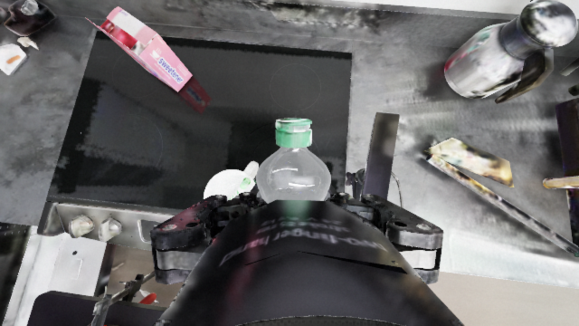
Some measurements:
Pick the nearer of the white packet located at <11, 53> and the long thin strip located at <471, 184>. the long thin strip
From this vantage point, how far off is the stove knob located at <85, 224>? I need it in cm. 50.3 cm
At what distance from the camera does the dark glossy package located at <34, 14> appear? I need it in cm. 56.7 cm
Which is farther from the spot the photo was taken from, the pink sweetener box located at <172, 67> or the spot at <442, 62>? the spot at <442, 62>
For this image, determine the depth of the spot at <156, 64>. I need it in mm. 460 mm
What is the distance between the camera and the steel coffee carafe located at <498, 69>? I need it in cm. 46.1 cm
